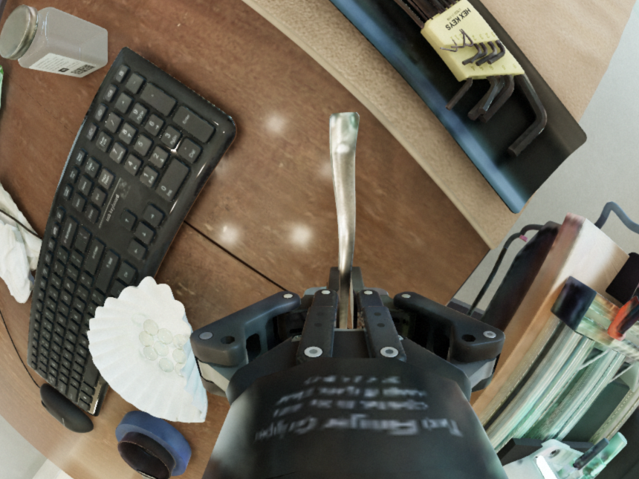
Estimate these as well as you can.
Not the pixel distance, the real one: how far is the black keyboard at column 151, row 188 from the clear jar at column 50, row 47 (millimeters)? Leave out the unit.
153
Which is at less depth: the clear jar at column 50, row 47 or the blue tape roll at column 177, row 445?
clear jar
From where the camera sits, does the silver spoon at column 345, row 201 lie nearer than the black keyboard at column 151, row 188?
yes
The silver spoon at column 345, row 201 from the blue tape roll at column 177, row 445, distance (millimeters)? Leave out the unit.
370
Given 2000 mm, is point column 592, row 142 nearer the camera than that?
yes
